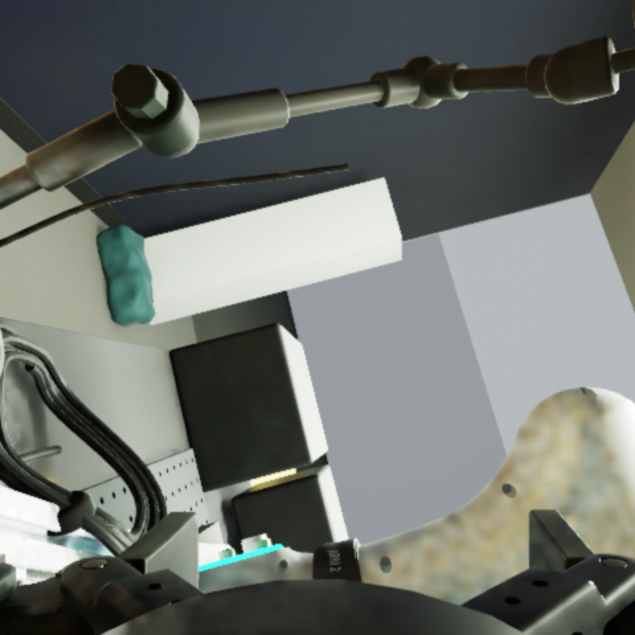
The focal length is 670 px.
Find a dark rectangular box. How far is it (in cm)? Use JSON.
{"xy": [226, 379], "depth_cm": 87.4}
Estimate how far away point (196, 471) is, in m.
0.825
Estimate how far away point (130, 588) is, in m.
0.107
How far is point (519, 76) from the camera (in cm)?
42.9
